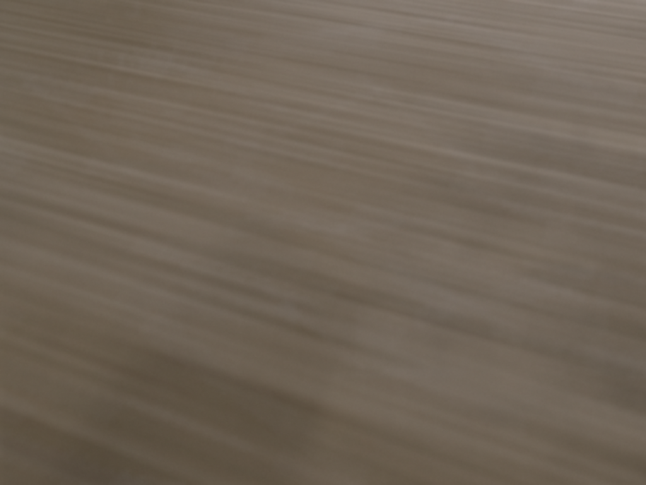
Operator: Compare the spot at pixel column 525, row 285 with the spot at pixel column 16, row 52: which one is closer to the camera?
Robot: Of the spot at pixel column 525, row 285 and the spot at pixel column 16, row 52, the one in front from the camera's view is the spot at pixel column 525, row 285.
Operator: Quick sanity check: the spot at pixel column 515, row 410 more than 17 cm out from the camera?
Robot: no
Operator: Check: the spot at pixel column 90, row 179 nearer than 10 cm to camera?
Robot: no
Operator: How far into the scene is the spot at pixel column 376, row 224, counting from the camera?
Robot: The camera sees the spot at pixel column 376, row 224 at a depth of 15.2 cm.
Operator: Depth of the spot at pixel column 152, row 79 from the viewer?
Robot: The spot at pixel column 152, row 79 lies at roughly 20.1 cm from the camera.
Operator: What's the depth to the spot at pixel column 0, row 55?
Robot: The distance between the lens and the spot at pixel column 0, row 55 is 21.4 cm.
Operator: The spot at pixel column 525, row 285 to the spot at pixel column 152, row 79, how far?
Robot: From the spot at pixel column 525, row 285 to the spot at pixel column 152, row 79 it is 12.9 cm.
